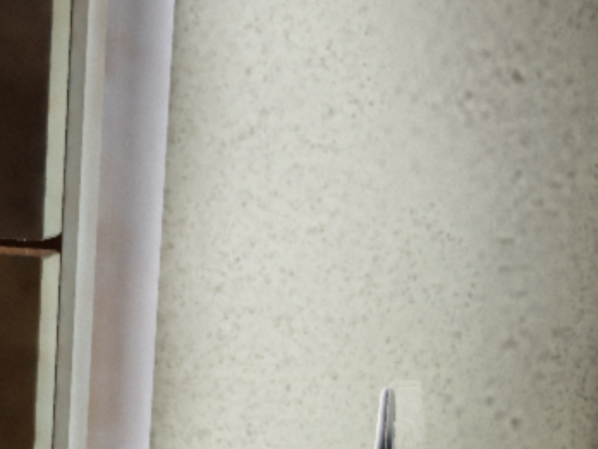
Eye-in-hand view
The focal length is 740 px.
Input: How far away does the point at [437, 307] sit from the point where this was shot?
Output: I'd say 526 mm.
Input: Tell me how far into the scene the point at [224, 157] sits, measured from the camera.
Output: Depth: 509 mm.
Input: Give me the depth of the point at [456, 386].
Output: Its depth is about 529 mm.
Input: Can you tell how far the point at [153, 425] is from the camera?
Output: Around 513 mm.
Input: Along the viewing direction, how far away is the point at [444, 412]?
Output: Estimated at 530 mm.
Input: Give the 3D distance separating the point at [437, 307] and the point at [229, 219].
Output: roughly 159 mm
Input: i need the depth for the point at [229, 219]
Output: About 511 mm from the camera.
